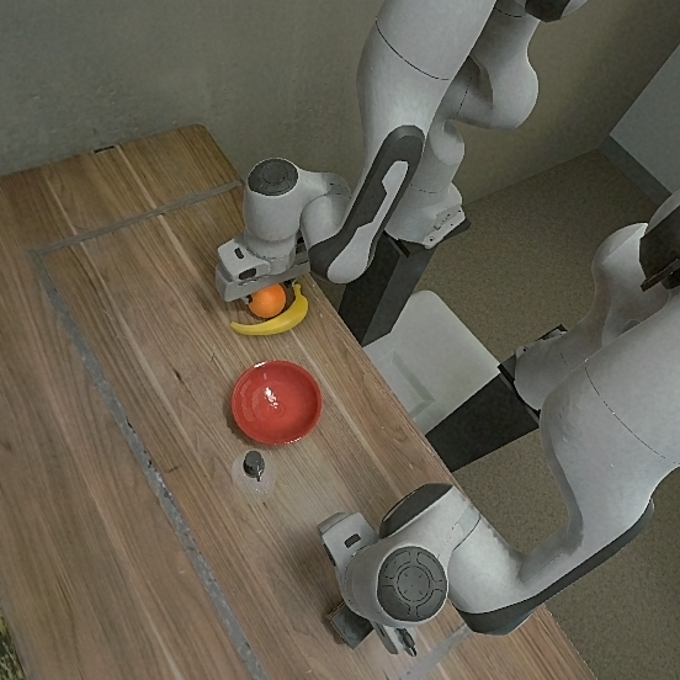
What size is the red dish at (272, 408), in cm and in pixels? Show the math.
Real span: about 16.3 cm
Edges: (230, 402), (321, 402)
Span in the image = 321 - 230 = 91 px
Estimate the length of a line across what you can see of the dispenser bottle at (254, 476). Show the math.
Real span: about 6.5 cm
Edges: (231, 476), (275, 476)
Span in the image = 275 - 231 = 44 px
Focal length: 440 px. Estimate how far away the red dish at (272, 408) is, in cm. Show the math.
Depth = focal length * real span / span in the image = 440 * 16.3 / 91 = 78.8 cm
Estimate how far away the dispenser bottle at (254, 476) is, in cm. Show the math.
Depth = focal length * real span / span in the image = 440 * 6.5 / 44 = 65.0 cm
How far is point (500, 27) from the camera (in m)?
0.602
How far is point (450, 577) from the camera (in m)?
0.489
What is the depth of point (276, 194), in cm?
61.4
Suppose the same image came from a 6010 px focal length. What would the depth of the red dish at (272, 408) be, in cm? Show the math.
Depth = focal length * real span / span in the image = 6010 * 16.3 / 91 = 1076.5 cm
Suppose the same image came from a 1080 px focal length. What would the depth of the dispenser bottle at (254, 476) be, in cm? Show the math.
Depth = focal length * real span / span in the image = 1080 * 6.5 / 44 = 159.5 cm
